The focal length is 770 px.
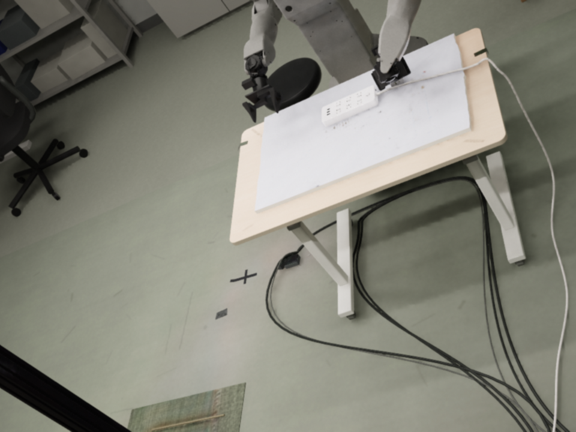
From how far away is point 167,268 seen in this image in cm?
390.4

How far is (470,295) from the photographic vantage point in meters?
2.80

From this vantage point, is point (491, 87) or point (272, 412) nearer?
point (491, 87)

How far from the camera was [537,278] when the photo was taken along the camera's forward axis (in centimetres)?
268.8

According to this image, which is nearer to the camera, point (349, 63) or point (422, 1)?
point (349, 63)

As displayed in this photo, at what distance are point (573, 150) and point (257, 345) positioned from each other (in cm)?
150.0

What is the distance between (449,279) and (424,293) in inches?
4.24

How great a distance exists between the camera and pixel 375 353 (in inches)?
112.56

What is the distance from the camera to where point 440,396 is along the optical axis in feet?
8.54

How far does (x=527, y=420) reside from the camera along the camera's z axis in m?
2.38

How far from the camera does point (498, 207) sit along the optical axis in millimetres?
2709

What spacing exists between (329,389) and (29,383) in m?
1.07

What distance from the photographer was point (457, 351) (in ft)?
8.79

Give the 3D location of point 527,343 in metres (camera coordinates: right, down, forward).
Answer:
(0.804, 0.429, 2.552)

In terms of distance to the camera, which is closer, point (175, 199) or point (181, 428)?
point (181, 428)

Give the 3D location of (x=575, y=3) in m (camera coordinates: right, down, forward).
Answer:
(1.327, -0.979, 3.496)

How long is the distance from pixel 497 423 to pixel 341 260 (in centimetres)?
97.9

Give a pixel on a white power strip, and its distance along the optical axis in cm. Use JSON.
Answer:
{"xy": [333, 112], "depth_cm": 273.3}
